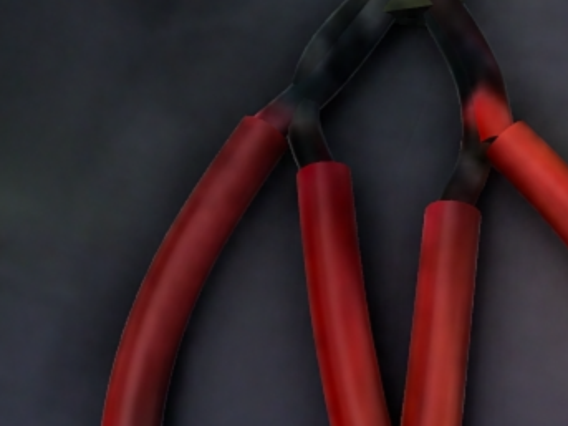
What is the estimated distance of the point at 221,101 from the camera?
0.631ft

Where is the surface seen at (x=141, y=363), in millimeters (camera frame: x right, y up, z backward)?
(-17, -18, -170)

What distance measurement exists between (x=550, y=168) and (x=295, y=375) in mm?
42

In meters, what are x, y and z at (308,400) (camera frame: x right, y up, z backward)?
(0.003, -0.024, -0.174)

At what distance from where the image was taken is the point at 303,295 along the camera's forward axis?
0.180 metres

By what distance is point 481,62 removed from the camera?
0.185 metres

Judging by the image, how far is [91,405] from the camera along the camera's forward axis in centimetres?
17.6

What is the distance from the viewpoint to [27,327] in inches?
7.10

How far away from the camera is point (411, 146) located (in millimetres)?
188

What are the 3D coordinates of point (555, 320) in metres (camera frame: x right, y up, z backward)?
(0.035, -0.014, -0.176)

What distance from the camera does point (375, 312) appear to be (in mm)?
178

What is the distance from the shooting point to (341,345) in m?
0.168

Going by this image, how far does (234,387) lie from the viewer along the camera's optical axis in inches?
6.90
